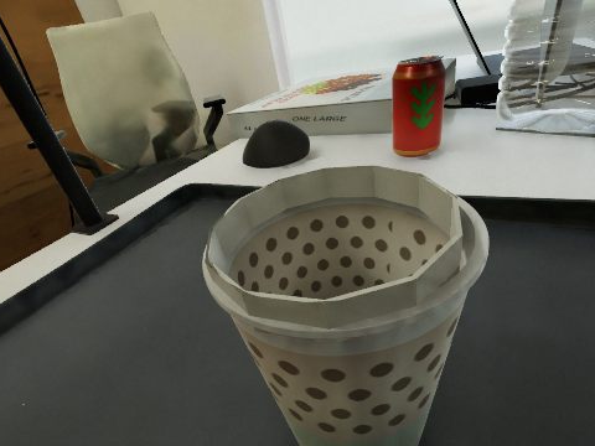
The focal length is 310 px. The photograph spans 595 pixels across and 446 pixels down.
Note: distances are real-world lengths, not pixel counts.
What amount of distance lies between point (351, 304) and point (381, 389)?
36 mm

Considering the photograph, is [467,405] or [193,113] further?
[193,113]

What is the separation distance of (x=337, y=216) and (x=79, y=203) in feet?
1.345

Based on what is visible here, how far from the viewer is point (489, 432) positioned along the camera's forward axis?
0.467 feet

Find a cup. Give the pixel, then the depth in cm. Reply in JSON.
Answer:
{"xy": [316, 283], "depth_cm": 15.7}

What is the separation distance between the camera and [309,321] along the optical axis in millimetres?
70

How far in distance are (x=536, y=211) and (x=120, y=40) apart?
1.626 meters

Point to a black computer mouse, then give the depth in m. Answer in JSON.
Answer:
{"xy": [262, 149], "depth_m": 0.503}

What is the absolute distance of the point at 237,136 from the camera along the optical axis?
72.9 centimetres

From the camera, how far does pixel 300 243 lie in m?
0.148

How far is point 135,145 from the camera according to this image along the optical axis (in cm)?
143.3

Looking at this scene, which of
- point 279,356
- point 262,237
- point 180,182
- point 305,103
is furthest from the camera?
point 305,103

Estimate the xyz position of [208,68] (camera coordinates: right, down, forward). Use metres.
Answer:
(-0.513, -0.893, 1.815)

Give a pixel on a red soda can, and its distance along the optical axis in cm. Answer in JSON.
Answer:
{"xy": [420, 134], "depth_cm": 41.6}

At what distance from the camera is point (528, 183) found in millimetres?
323

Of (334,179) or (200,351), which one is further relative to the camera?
(200,351)

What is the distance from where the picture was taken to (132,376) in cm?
20.7

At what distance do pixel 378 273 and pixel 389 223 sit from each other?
1.04 inches

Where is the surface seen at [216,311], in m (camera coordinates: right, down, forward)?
(-0.063, 0.069, 0.244)

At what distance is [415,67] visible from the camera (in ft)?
1.257
